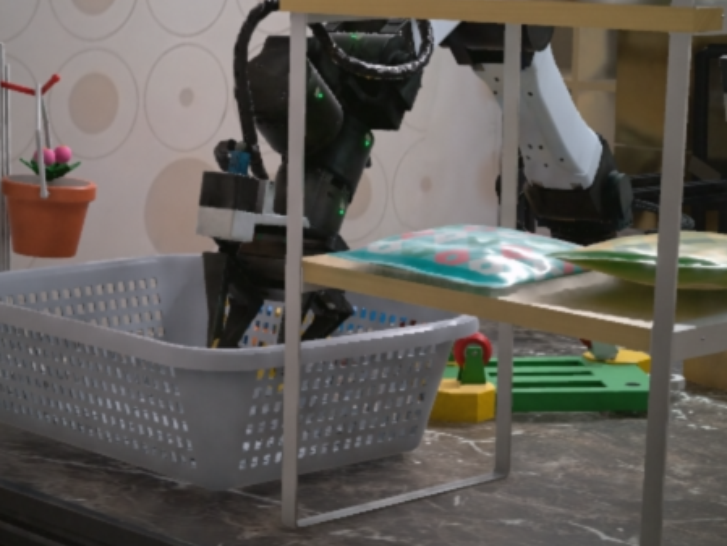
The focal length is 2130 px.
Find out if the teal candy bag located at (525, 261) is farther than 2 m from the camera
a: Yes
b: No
b
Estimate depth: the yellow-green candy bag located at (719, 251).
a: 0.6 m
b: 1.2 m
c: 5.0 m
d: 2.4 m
b
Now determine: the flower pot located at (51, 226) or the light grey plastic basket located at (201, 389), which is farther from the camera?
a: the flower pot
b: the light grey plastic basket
a
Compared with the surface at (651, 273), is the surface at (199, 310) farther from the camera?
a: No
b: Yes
b
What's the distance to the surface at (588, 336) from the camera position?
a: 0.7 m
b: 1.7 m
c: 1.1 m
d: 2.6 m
c
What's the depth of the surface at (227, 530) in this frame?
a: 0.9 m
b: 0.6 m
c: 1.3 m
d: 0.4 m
c
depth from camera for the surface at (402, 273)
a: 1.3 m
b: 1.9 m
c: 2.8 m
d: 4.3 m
a
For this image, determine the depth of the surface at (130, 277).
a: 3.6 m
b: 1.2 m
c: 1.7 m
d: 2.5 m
c
